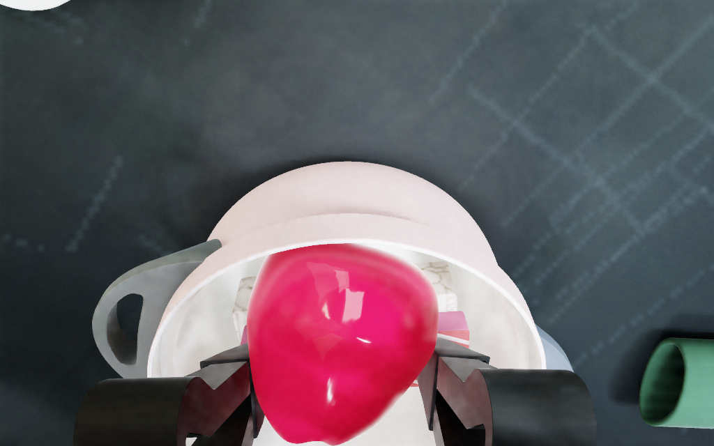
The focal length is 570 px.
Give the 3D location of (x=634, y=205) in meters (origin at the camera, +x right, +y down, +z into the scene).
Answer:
(0.096, -0.006, 0.197)

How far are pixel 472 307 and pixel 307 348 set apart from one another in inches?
3.83

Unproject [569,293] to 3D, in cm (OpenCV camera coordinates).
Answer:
(8.2, 2.7, 22.0)

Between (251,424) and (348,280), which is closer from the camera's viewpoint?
(348,280)

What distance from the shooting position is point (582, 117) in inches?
7.06

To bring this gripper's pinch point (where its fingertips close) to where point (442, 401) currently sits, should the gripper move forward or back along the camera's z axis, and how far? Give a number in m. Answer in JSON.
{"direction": "back", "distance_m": 0.026}

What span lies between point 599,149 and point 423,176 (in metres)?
0.058

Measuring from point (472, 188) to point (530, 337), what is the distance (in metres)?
0.055

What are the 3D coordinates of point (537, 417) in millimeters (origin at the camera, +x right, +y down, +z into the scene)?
(34, 37, 108)

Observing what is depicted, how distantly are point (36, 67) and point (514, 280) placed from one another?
0.581 feet

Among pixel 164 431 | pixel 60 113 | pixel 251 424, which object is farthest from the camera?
pixel 60 113

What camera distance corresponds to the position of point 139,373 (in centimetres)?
17.3

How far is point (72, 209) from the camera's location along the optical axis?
0.201 metres

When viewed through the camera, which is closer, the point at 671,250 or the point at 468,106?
the point at 468,106

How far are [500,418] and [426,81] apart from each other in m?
0.104

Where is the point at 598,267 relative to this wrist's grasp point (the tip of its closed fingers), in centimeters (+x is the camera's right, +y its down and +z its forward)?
(9.4, -2.6, 2.5)

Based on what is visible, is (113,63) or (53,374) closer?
(113,63)

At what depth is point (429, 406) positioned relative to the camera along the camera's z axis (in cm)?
16.3

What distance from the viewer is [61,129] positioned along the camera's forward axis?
18.4 centimetres

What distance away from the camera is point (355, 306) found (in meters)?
0.136

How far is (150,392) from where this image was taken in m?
0.111

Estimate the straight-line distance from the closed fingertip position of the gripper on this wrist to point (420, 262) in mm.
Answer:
44

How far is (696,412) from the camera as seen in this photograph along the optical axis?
0.217 m

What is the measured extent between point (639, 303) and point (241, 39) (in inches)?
6.93

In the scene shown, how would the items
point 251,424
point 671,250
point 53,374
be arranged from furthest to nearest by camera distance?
point 53,374 → point 671,250 → point 251,424

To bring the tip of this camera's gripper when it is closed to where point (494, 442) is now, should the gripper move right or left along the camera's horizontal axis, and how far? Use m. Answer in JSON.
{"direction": "right", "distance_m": 0.030}

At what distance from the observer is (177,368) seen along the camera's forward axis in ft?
0.573
